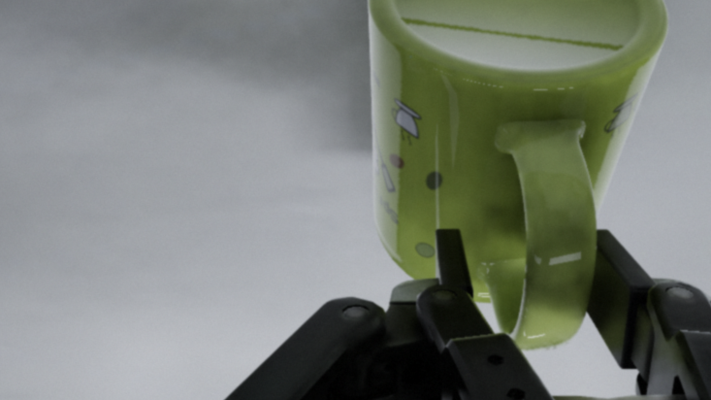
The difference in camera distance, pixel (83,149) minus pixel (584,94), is 5.7 inches.
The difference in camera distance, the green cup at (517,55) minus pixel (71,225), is -7.1 inches.
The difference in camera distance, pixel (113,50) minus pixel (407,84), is 3.3 inches.
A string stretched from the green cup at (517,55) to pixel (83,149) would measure 8.4 inches.
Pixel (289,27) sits 9.0 inches from the camera.
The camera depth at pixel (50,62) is 9.8 inches.
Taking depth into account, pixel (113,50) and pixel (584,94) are 7.2 inches apart.
